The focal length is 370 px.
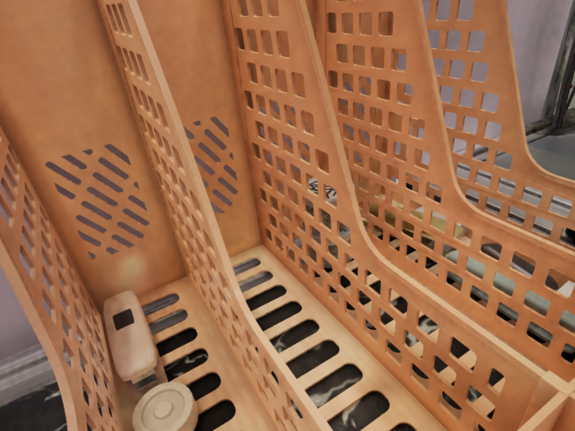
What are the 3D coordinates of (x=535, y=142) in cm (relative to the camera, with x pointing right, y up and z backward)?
(35.9, 10.5, -53.4)

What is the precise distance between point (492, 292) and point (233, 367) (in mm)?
184

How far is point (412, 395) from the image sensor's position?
225mm

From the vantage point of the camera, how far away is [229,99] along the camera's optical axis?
0.29 m

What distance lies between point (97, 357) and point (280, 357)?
13.9 centimetres

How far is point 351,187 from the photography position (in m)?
0.21

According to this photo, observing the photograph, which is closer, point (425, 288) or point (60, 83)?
point (425, 288)

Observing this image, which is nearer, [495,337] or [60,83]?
[495,337]

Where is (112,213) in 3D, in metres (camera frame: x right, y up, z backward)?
(-0.136, 0.002, -0.284)

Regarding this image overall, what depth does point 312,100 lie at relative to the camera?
0.21 metres

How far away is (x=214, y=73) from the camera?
0.28m

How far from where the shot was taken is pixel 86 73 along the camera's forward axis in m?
0.24

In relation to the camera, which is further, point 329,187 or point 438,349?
point 329,187

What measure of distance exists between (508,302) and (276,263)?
18.8cm

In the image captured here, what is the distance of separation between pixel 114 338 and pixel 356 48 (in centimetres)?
30.9

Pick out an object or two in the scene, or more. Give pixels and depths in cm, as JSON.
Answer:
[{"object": "small rounded block", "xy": [144, 372], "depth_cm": 22.9}, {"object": "orange plastic organizer", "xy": [165, 68], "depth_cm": 26.0}]

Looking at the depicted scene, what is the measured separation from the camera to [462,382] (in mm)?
181

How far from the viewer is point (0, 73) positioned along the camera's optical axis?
0.22m
